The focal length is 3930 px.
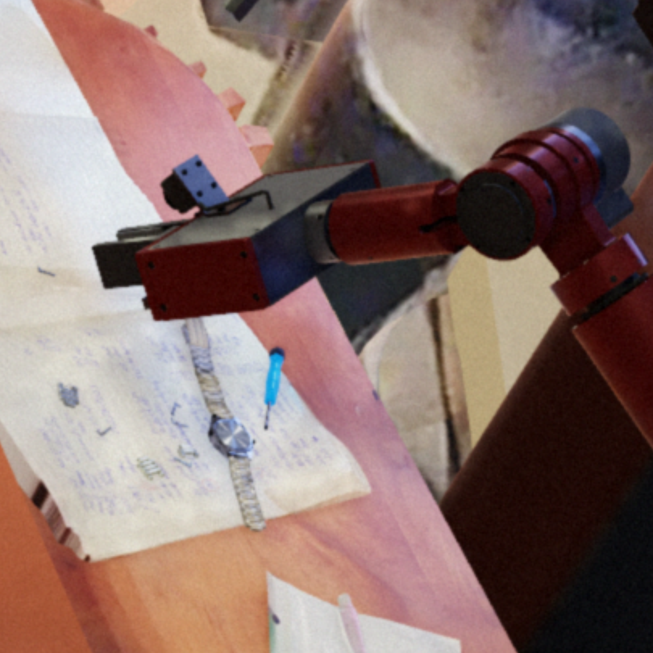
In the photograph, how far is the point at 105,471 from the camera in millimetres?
2390

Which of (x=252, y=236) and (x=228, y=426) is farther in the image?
(x=228, y=426)

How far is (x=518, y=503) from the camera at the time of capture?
2715 mm

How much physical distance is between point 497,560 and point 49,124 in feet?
1.438

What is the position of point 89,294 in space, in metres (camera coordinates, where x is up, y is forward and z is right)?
(0.021, 2.508, -0.152)

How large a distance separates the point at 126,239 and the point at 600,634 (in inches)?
20.64

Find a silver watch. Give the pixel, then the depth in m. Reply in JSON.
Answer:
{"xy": [226, 424], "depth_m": 2.467}

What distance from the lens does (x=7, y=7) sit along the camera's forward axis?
2.720 meters

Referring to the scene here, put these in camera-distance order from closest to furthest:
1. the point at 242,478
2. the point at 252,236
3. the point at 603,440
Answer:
the point at 252,236
the point at 242,478
the point at 603,440

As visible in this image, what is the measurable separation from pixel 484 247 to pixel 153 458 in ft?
0.904

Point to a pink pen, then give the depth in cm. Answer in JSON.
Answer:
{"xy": [357, 637], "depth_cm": 237.1}

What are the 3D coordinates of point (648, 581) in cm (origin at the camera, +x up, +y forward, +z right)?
(-17.6, 271.2, 22.2)

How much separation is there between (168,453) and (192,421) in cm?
4.1

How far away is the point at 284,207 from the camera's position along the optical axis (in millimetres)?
2340

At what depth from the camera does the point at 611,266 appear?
2281mm

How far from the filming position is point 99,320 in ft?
8.187

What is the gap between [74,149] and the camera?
261.3 cm

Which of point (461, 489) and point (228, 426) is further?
point (461, 489)

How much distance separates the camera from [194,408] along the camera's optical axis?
8.118ft
